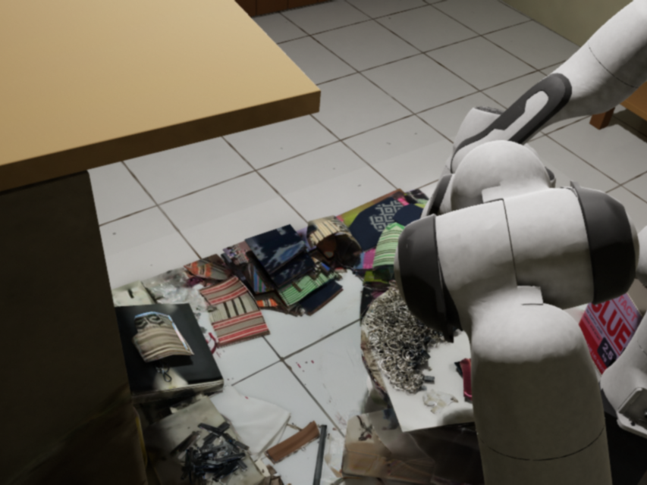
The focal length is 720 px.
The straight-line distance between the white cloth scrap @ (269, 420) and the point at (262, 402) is 0.05 meters.
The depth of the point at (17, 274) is 0.76 meters.
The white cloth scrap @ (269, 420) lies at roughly 1.44 meters from the camera.
